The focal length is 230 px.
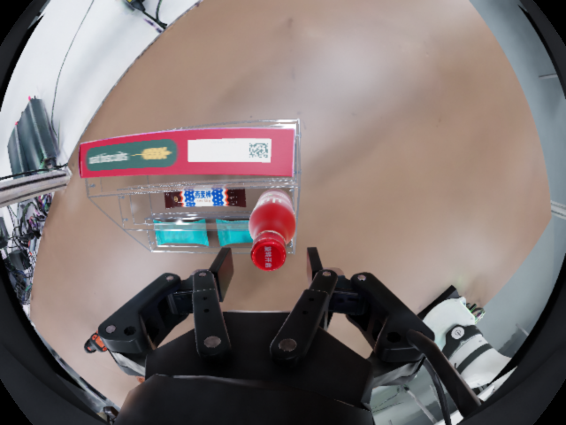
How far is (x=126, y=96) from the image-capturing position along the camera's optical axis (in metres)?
0.367

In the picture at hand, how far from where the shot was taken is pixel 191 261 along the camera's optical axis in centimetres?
46.2

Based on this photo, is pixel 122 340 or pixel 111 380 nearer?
pixel 122 340

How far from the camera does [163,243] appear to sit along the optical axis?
0.432 m

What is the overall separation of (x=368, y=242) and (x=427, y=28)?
52.5 cm

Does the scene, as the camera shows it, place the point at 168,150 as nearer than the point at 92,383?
Yes

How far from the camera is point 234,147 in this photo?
0.582 ft

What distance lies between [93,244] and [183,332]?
0.347 metres

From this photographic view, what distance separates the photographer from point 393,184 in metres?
0.418

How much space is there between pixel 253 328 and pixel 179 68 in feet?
1.564

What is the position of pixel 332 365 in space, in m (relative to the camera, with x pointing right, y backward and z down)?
(0.016, -0.062, 0.051)

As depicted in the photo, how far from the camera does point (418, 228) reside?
17.40 inches

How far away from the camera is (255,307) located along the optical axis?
49.1 cm

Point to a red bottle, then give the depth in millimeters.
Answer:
(277,204), 234 millimeters

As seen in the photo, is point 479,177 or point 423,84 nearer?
point 423,84

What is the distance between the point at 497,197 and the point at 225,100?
717 millimetres

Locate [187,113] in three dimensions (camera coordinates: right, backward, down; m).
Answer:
(-0.186, -0.384, -0.191)

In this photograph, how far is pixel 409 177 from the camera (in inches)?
16.29
